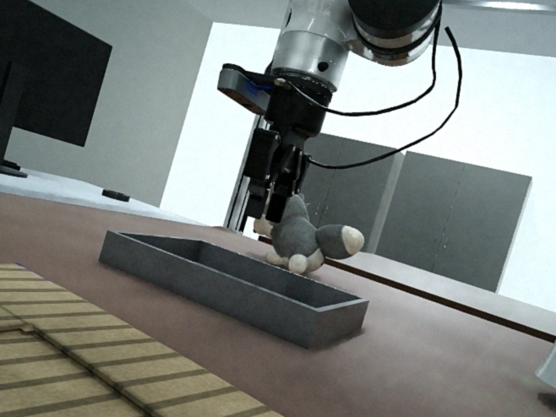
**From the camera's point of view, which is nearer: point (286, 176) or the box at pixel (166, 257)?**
box at pixel (166, 257)

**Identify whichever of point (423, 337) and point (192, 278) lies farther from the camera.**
point (423, 337)

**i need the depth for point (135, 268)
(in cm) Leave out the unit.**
58.1

